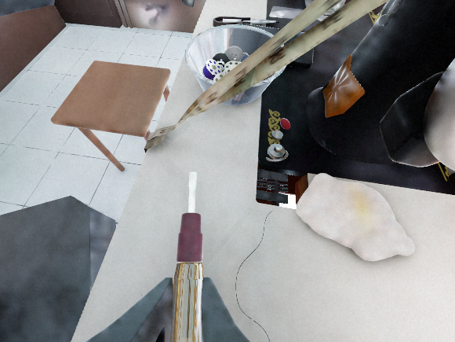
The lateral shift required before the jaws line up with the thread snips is 0.059 meters to the right.
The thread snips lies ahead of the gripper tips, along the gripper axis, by 0.230 meters.
